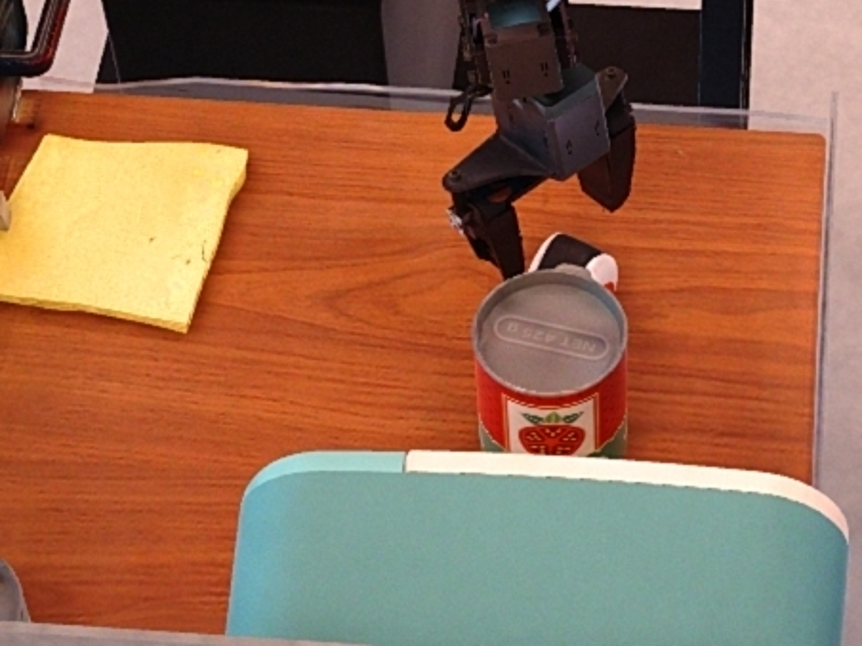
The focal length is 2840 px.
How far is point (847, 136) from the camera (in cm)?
229.6
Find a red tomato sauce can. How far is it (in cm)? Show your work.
Pixel: (561, 403)
Edge pixels: (475, 361), (627, 361)
Size in the image = 627 - 475 = 152 px
True size ≈ 6.4 cm
Distance from the camera = focal length · true size / size in the image = 2840 · 6.4 / 152 = 119.6 cm
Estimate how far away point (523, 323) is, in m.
1.204
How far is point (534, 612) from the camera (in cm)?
102.6
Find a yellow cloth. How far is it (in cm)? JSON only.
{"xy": [126, 252], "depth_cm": 131.1}
